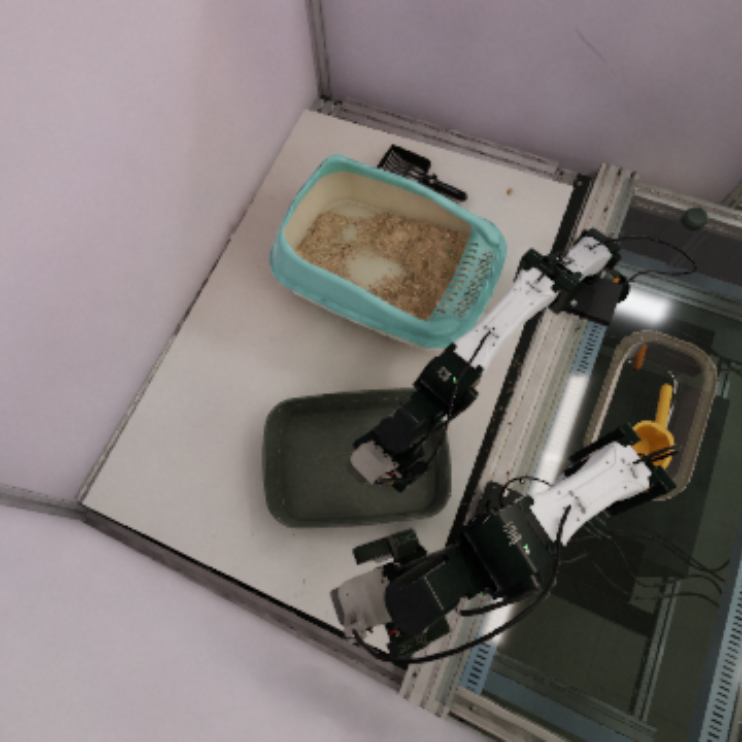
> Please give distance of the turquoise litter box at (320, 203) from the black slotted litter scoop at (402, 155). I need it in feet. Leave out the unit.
0.8
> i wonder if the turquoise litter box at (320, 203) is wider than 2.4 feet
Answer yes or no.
No
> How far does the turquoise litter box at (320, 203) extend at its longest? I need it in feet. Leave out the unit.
1.6
